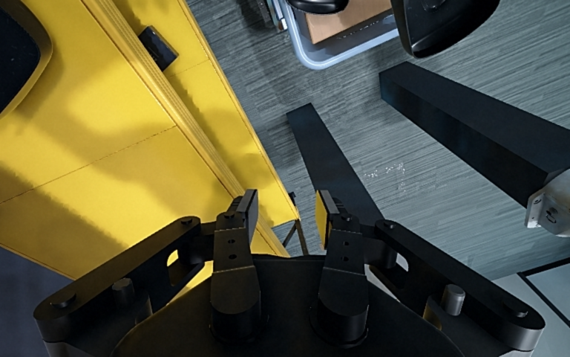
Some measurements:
Do you think point (336, 53) or point (285, 193) is closer to the camera? Closer: point (336, 53)
What's the depth to point (111, 63) (centimetres)? Roughly is fine. About 32 cm from the camera.
Is it the case that point (188, 26) is closer to the camera than point (314, 307)? Reply YES or NO. NO.
What distance is point (349, 332) from the camera at (centimetres)? Roughly is fine. About 5 cm from the camera.
Can you estimate how far point (349, 332) is from point (336, 53) (centimetres)? Roughly is fine. Approximately 65 cm.
What's the z-distance of point (130, 31) from the camera (centimetres)? Roughly is fine. It's about 33 cm away.
